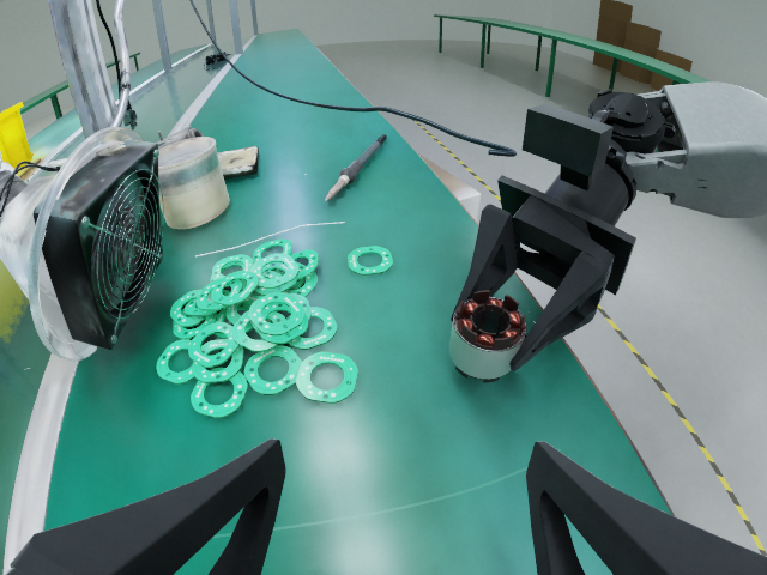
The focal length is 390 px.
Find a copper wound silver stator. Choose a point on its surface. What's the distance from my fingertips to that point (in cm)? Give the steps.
Where the fingertips would meet: at (405, 461), depth ~ 10.4 cm
Copper wound silver stator: at (487, 330), depth ~ 24.7 cm
Forward = object depth - fingertip depth = 24.7 - 10.4 = 14.3 cm
Right of the fingertips ~ 6.1 cm
Down from the fingertips ~ -2.2 cm
Total distance = sqrt(forward**2 + right**2 + down**2) = sqrt(14.3**2 + 6.1**2 + (-2.2)**2) = 15.7 cm
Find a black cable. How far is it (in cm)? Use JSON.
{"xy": [509, 151], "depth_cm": 33.2}
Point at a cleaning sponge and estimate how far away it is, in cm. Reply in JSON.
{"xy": [235, 158], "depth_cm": 51.6}
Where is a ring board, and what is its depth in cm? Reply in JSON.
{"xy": [260, 304], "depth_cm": 29.3}
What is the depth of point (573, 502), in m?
0.068
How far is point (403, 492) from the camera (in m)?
0.200
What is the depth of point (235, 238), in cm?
39.3
